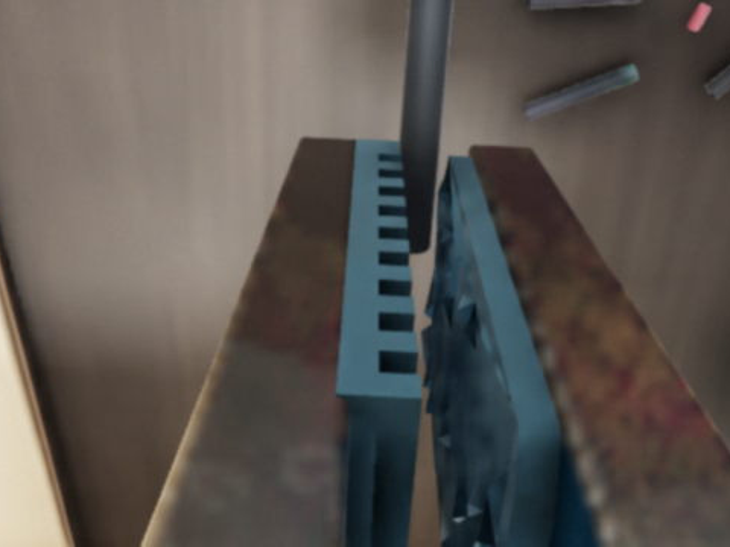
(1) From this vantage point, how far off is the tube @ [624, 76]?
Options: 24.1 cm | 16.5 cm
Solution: 16.5 cm
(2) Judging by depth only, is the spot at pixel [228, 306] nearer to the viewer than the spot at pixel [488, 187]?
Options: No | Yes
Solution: No
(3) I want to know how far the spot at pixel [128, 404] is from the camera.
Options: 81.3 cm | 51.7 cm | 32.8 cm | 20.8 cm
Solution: 20.8 cm
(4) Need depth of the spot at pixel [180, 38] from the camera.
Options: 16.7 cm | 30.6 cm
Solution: 16.7 cm
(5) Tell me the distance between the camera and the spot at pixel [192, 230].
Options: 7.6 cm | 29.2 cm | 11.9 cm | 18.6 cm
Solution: 18.6 cm
